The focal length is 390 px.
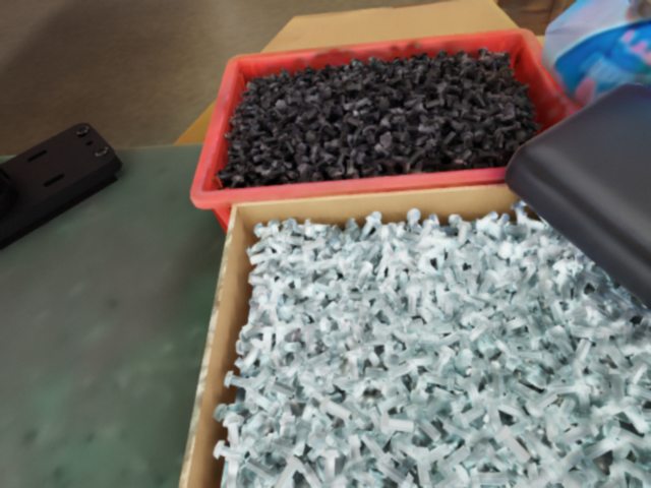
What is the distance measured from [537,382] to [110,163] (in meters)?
0.292

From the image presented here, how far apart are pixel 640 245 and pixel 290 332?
0.125 meters

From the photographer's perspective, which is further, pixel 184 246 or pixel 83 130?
pixel 83 130

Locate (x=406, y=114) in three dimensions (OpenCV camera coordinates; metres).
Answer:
(0.041, -0.066, 0.200)

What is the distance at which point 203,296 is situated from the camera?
0.740 feet

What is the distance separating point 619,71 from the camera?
179 mm

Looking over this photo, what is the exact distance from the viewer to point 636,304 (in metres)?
0.144

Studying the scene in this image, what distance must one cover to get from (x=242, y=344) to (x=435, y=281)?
0.081 metres

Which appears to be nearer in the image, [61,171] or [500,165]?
[500,165]

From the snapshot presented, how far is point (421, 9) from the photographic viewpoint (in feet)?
2.056

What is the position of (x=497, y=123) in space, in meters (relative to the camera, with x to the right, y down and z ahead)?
(0.085, -0.060, 0.195)

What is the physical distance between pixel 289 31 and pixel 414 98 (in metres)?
0.525

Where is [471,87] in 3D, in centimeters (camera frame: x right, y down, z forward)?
(7.9, -8.4, 21.2)

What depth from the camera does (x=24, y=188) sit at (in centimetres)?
27.6

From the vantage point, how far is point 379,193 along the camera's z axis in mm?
175

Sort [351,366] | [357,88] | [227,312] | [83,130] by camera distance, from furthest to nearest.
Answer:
[83,130], [357,88], [227,312], [351,366]

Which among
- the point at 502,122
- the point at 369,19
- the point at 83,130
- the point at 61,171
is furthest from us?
the point at 369,19

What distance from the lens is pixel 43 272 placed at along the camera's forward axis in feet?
0.826

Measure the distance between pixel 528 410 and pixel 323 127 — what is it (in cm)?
15.2

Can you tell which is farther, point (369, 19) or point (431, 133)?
point (369, 19)

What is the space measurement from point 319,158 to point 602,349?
0.460 feet

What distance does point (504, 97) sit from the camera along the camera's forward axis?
204 millimetres

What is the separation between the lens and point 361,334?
0.491 ft
